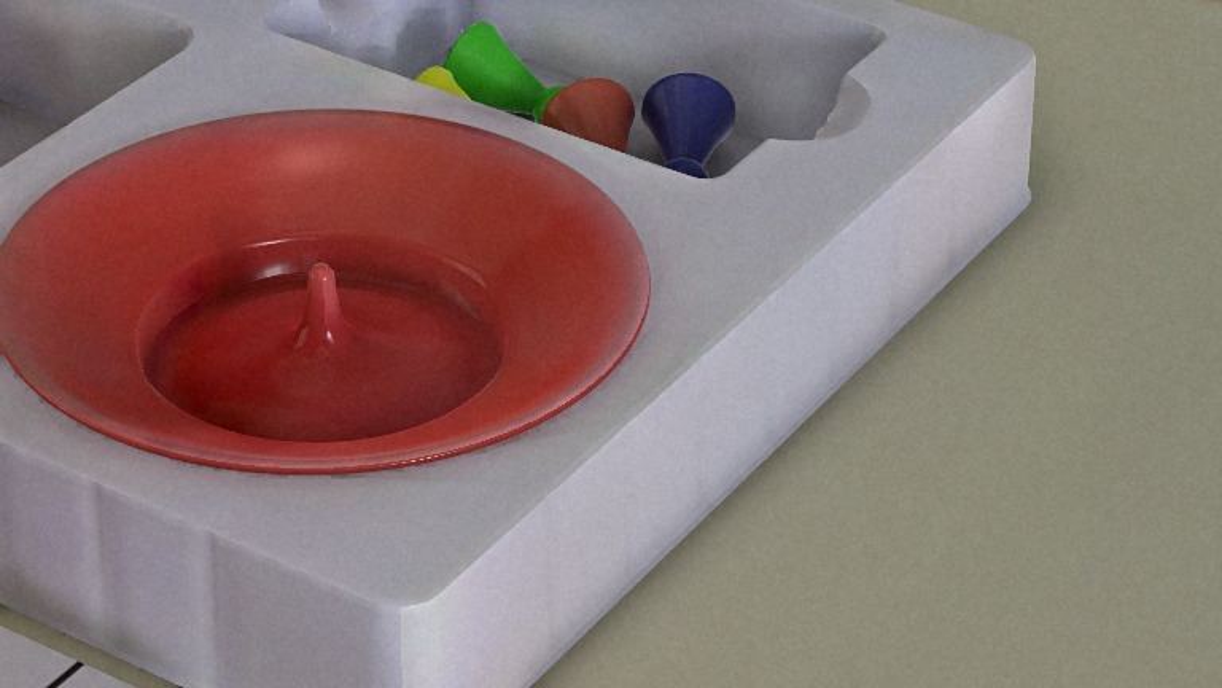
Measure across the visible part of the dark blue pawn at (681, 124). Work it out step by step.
Real size: about 1.7 cm
Edge pixels: (665, 160), (705, 76)
Size in the image = sqrt((705 - 665)^2 + (160 - 76)^2) = 93 px
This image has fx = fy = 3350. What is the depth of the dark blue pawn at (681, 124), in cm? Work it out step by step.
Depth = focal length * real size / size in the image = 3350 * 1.7 / 93 = 61.2 cm
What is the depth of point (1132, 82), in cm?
63.7
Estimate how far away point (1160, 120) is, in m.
0.626
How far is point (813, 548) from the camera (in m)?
0.515
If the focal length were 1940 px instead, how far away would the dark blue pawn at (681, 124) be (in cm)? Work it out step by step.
Depth = focal length * real size / size in the image = 1940 * 1.7 / 93 = 35.5 cm
